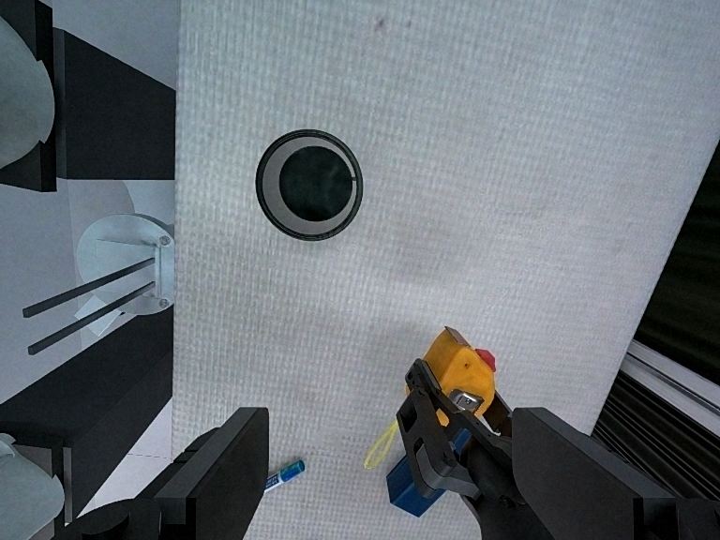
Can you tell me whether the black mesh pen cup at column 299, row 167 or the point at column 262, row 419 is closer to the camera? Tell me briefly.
I'd say the point at column 262, row 419.
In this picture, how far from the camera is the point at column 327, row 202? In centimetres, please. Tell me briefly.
Roughly 34.8 centimeters from the viewpoint.
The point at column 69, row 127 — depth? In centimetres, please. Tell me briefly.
It's 32.2 centimeters away.
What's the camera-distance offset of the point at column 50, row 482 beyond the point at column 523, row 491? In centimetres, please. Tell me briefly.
Approximately 33.3 centimeters.
